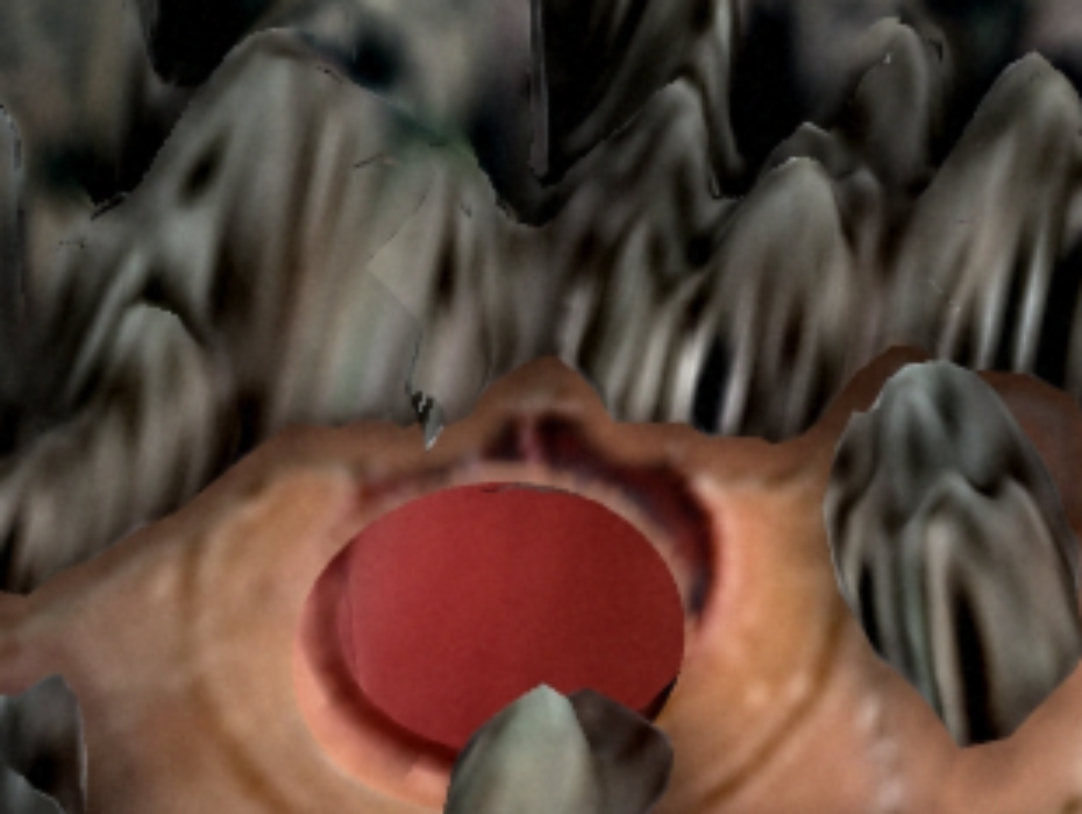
[request] Actual length of the small clod at (909, 487), please. Measure in cm. Round it.
[reply] 2 cm.
[request] 4 cm: is the small clod at (909, 487) wider than that?
[reply] No.
